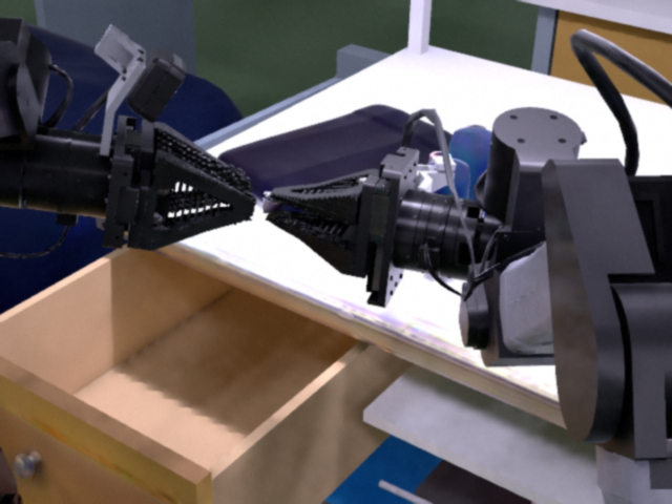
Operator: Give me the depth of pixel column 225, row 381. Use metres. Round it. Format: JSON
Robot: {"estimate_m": 1.07}
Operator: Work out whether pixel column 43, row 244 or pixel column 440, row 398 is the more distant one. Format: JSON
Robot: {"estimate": "pixel column 43, row 244"}
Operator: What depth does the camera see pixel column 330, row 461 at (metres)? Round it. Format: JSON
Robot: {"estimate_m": 0.92}
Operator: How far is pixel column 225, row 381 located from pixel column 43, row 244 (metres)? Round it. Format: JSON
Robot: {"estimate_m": 0.24}
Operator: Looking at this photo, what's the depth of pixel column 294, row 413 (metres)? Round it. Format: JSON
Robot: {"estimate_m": 0.84}
